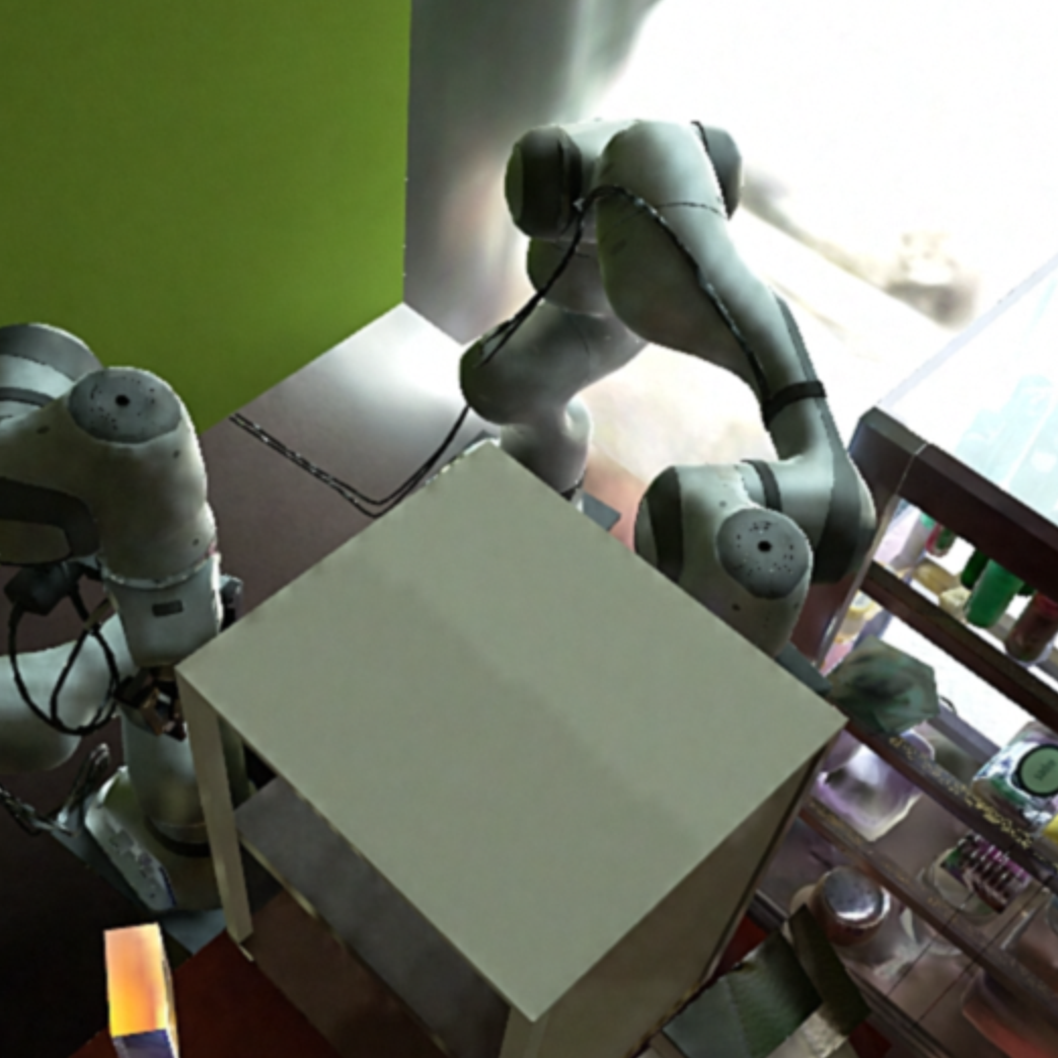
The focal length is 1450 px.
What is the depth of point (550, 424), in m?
1.66
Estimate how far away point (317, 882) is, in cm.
106.4
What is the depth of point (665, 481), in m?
1.11
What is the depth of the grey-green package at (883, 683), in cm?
164.5
